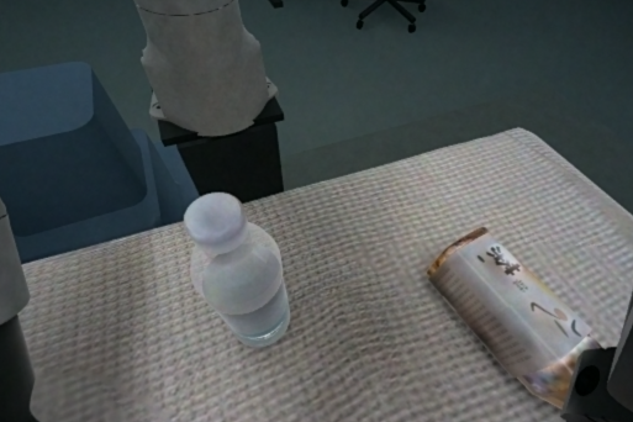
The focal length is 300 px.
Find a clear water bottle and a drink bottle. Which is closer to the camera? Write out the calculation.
Clear water bottle: at (237, 275), depth ≈ 17.0 cm
Drink bottle: at (473, 275), depth ≈ 25.8 cm
Compare the depths: 17.0 < 25.8
Closer: clear water bottle
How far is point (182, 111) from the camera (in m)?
0.401
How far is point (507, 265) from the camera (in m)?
0.263
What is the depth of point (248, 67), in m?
0.396
